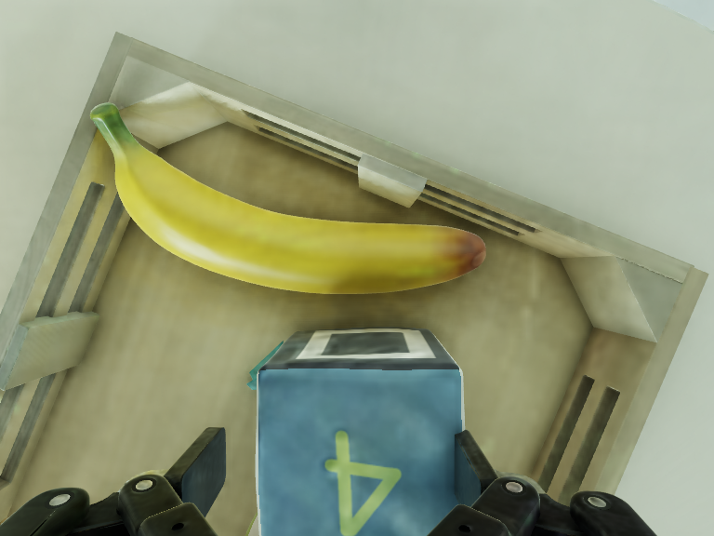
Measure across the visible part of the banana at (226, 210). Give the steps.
Physical size ≈ 15.3 cm
Endpoints: (115, 170), (432, 284)
Size in pixels = √((432 - 115)² + (284 - 170)²) = 337 px
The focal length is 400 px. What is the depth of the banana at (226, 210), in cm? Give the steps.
Depth = focal length × physical size / size in pixels = 400 × 15.3 / 337 = 18.2 cm
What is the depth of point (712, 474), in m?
0.227
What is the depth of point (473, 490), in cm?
12.2
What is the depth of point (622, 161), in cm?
22.7
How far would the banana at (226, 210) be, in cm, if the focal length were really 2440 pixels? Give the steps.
Depth = focal length × physical size / size in pixels = 2440 × 15.3 / 337 = 110.8 cm
